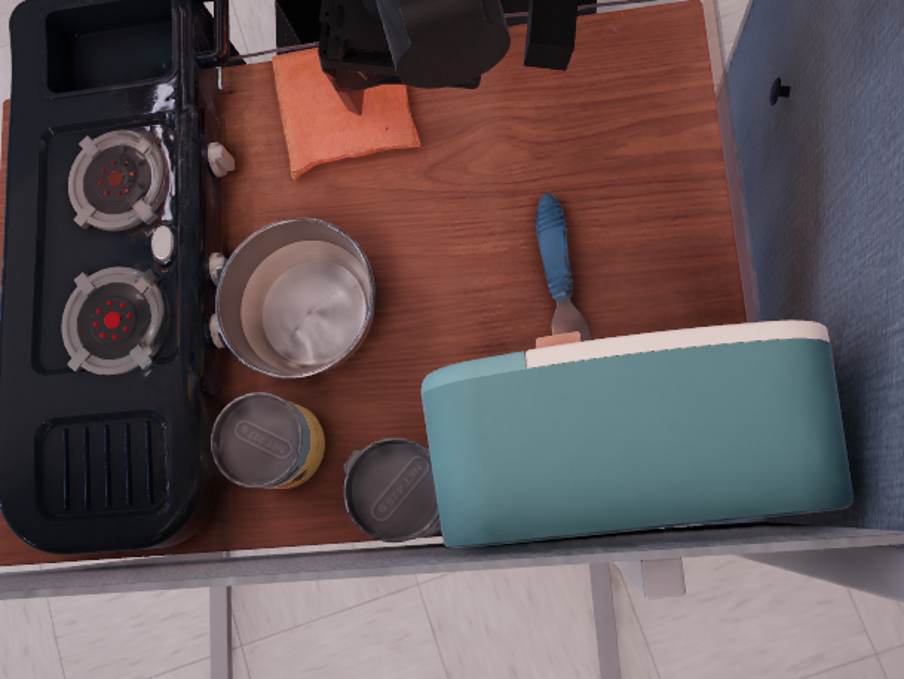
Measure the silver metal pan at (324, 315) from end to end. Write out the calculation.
Actual size: about 11.9 cm
Edges: (294, 218), (294, 378)
Size in pixels = 378 - 218 = 160 px
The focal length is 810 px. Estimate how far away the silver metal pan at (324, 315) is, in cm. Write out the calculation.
Distance from the camera = focal length * actual size / size in pixels = 810 * 11.9 / 160 = 60.2 cm
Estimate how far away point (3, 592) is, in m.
0.414
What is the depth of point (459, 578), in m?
1.278
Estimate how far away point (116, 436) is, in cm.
59.0
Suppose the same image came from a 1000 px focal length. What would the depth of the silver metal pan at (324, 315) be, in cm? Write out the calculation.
Distance from the camera = focal length * actual size / size in pixels = 1000 * 11.9 / 160 = 74.4 cm
